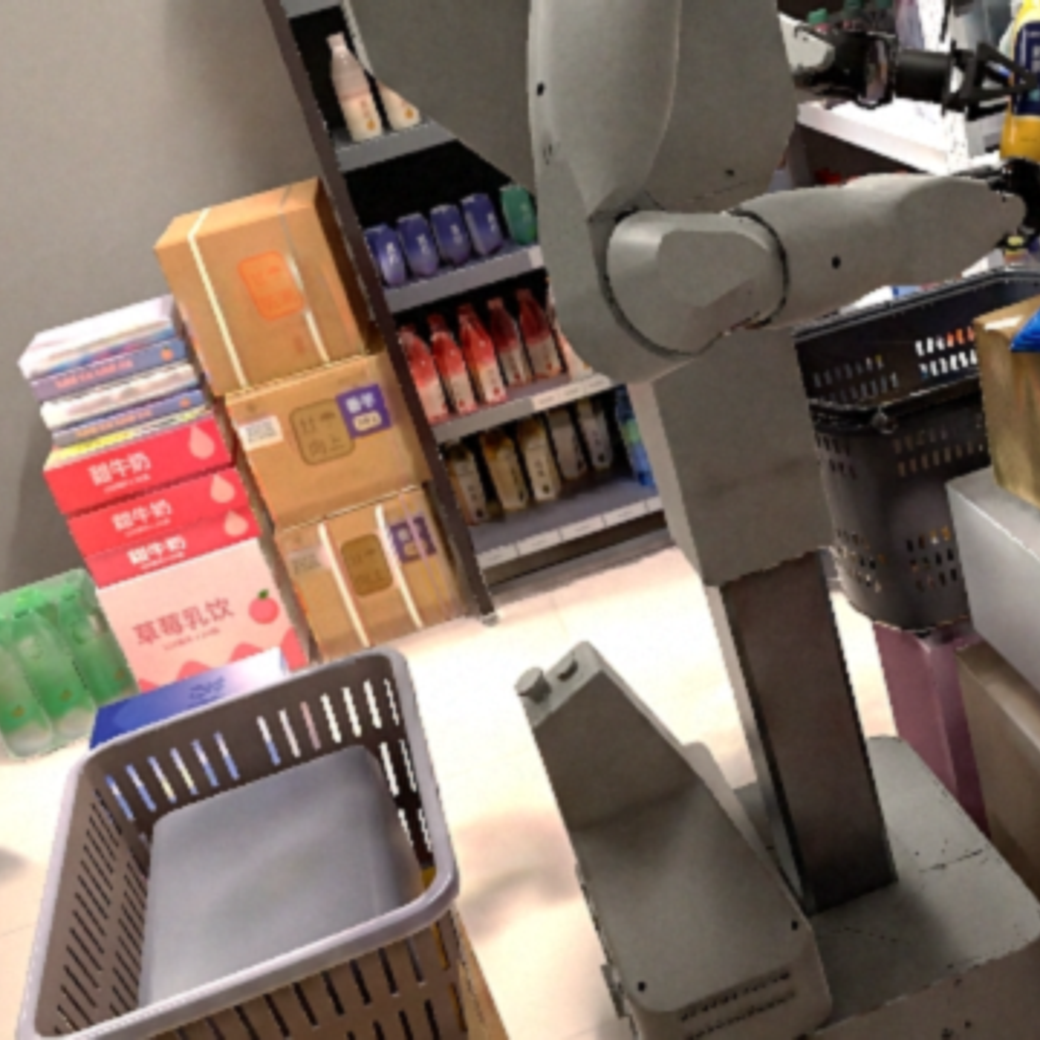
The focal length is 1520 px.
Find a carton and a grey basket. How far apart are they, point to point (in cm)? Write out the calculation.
Carton: at (255, 273), depth ≈ 308.4 cm
Grey basket: at (93, 925), depth ≈ 121.5 cm
Difference across the image ≈ 93.4 cm
Depth difference = 308.4 - 121.5 = 186.9 cm
Distance = sqrt(difference across the image^2 + depth difference^2) = sqrt(93.4^2 + 186.9^2) = 208.9 cm
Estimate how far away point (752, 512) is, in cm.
163.7
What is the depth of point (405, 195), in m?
3.39
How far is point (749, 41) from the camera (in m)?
1.45
